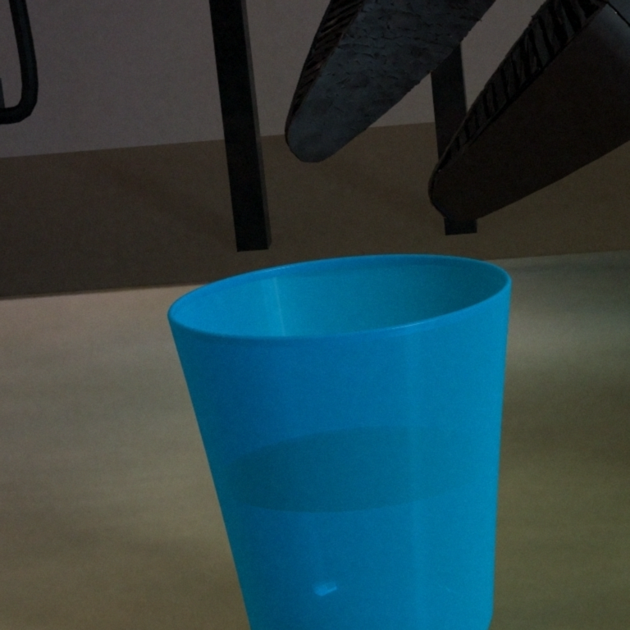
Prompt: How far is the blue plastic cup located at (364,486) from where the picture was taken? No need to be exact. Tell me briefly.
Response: 0.51 meters or so.

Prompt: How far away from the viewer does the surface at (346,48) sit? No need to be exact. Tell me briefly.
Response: 0.57 meters from the camera.

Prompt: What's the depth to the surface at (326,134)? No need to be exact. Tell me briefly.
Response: Estimated at 0.58 meters.

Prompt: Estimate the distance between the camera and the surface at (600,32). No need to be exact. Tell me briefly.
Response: I'd say 0.46 meters.

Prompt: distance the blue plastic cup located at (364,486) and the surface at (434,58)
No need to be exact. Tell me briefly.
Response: About 0.13 meters, straight-line.

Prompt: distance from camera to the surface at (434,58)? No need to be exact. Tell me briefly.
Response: Maybe 0.58 meters.

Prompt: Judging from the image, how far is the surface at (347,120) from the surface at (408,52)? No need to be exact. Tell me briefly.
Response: That's roughly 0.02 meters.

